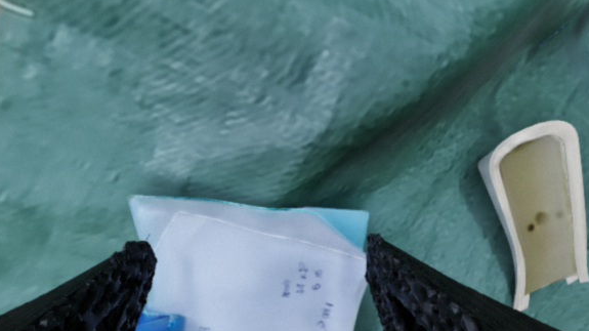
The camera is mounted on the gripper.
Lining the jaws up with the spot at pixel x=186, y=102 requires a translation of 3.7 centimetres left and 4.9 centimetres up.
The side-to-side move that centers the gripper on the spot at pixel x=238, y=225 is 1.3 centimetres left.
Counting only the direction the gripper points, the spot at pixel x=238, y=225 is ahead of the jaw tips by 3.1 centimetres.
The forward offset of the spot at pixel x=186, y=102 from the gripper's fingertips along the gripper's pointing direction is 5.3 centimetres.
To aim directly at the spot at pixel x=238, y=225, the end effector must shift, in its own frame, down.
